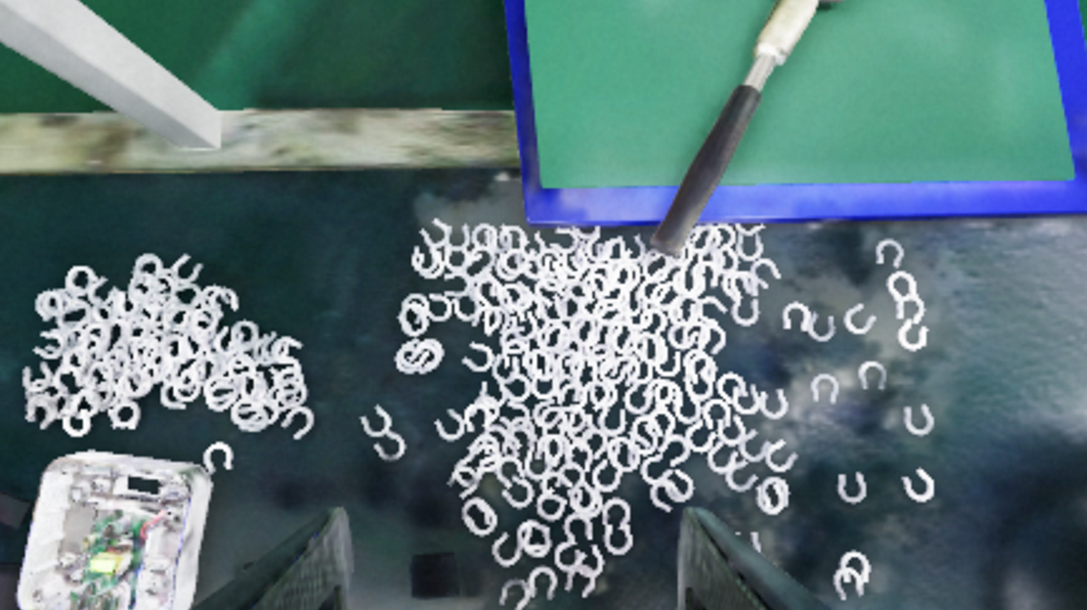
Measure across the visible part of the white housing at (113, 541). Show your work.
Actual size ≈ 10.6 cm
Endpoints: (30, 529), (197, 553)
Apparent size = √((197 - 30)² + (553 - 529)²) = 169 px
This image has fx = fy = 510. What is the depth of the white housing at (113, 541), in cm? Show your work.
Depth = focal length · actual size / apparent size = 510 · 10.6 / 169 = 32.0 cm
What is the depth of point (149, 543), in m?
0.347
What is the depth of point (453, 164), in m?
0.386
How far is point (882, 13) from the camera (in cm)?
38.4
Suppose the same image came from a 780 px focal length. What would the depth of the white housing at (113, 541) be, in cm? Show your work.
Depth = focal length · actual size / apparent size = 780 · 10.6 / 169 = 48.9 cm
